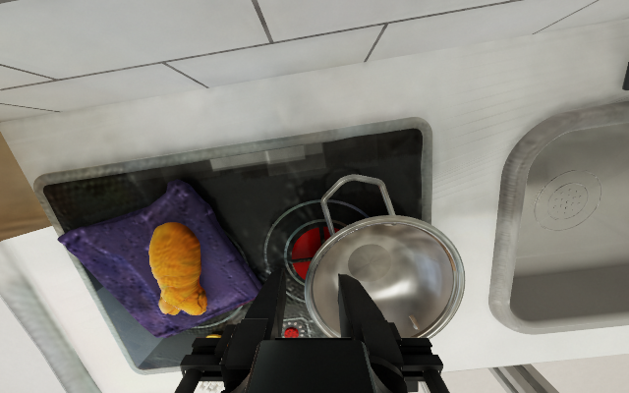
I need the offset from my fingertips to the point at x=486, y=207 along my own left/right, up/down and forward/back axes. Right 12.7 centimetres, up 3.9 centimetres and forward 3.1 centimetres.
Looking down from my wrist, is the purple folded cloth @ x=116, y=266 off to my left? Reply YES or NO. YES.
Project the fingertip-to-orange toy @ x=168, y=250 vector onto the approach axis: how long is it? ~0.5 centimetres.
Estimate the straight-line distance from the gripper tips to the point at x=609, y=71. ~22.3 centimetres.
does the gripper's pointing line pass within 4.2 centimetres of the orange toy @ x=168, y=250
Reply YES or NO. NO.
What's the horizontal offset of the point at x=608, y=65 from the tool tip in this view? Right 17.9 centimetres.
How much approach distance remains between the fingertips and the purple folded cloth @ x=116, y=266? ~1.7 centimetres.
